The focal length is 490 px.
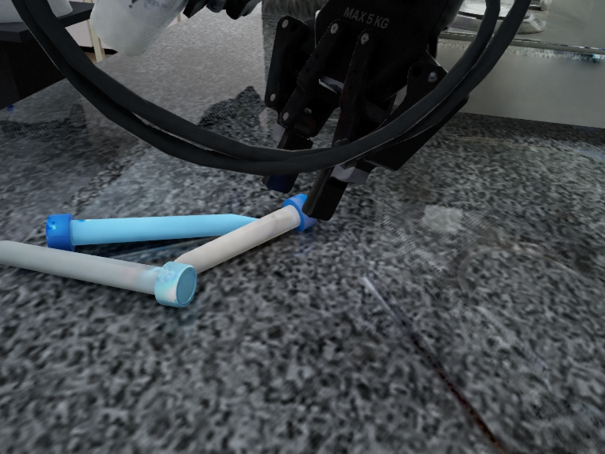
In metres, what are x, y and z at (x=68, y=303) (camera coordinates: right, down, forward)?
(-0.116, 0.038, 0.256)

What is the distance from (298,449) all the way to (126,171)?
0.256 metres

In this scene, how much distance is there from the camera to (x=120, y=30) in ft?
1.513

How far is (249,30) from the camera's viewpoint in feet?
2.498

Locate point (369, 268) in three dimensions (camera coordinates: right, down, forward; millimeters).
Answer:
(39, 24, 283)

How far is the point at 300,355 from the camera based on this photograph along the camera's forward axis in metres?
0.228

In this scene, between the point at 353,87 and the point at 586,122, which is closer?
the point at 353,87

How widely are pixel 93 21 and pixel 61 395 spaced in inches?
14.88

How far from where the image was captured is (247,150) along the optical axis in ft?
0.487

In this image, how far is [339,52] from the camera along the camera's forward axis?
28.1 cm

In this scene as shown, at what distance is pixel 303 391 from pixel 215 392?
3.7cm

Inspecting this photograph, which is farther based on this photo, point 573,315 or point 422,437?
point 573,315

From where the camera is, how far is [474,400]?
20.9cm

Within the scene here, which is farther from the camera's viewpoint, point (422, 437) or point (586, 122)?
point (586, 122)

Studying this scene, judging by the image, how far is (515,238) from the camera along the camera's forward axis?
0.312 metres

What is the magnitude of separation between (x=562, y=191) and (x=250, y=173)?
12.01 inches

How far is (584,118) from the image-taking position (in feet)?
1.396
